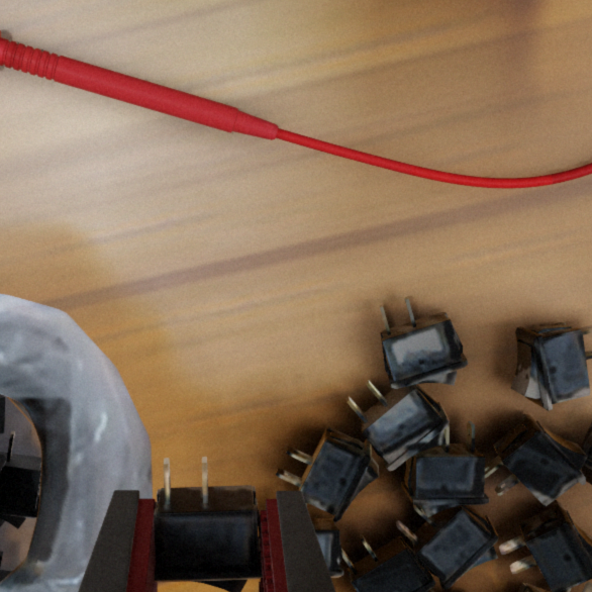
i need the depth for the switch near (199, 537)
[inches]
7.1
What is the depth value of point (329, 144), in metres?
0.268
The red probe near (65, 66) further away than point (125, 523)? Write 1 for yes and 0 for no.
1
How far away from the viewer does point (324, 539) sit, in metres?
0.278
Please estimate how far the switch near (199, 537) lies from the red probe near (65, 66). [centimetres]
13.1
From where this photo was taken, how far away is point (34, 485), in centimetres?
26.5
